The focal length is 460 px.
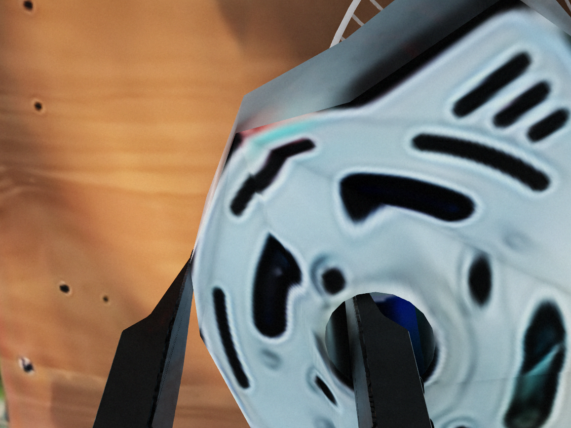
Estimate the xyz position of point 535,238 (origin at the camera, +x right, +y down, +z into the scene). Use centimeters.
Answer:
(5.9, 0.6, 10.8)

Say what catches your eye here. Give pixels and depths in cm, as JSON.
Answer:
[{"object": "white wire basket", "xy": [341, 29], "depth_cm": 20.6}]

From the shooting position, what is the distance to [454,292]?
11.4cm

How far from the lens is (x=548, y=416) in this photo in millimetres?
119

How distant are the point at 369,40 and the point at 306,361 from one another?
91mm

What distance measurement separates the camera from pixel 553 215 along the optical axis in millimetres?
104

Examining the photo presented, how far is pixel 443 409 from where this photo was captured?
12.2 centimetres

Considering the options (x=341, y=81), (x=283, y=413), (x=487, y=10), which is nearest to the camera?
(x=487, y=10)

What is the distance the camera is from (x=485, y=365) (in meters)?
0.117

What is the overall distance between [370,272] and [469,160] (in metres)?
0.035

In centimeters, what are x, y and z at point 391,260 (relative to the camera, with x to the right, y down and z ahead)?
(2.6, 1.2, 11.5)

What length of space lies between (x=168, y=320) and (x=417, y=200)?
2.69 inches

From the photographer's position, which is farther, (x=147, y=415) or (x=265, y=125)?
(x=265, y=125)

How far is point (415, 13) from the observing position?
105 millimetres

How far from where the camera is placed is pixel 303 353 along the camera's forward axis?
0.136 meters

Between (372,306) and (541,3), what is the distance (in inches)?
3.02

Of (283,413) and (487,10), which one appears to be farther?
(283,413)

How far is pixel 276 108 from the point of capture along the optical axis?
11.8cm
